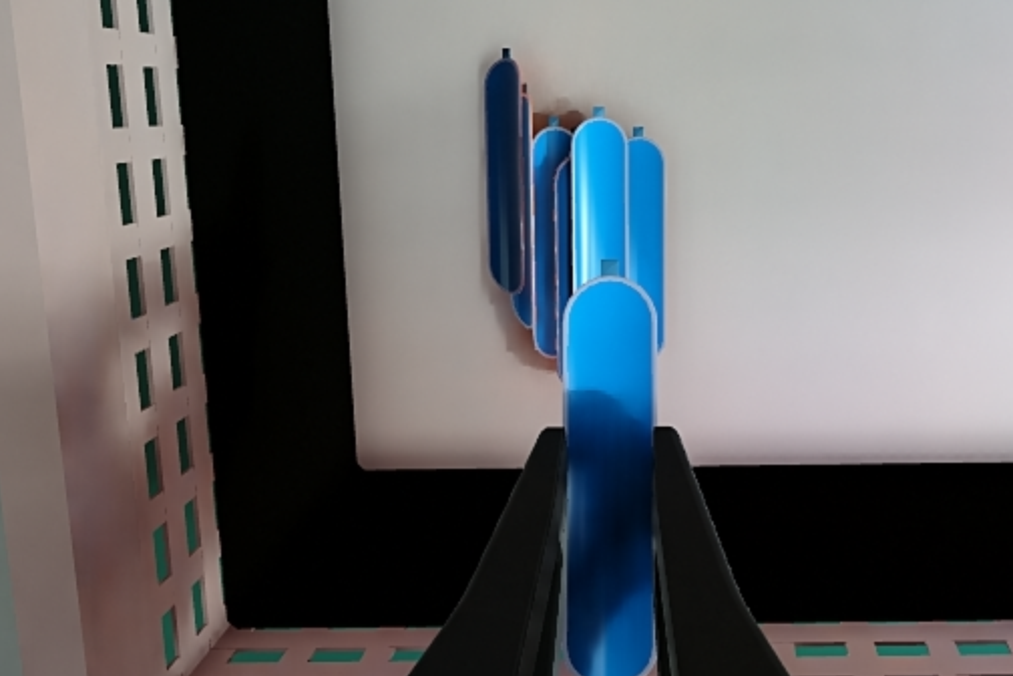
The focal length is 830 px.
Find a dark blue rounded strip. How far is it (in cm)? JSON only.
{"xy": [499, 101], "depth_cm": 21.7}
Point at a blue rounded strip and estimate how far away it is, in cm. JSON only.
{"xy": [610, 220], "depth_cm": 21.4}
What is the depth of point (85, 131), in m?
0.141
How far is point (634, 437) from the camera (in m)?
0.126
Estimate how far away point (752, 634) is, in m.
0.084
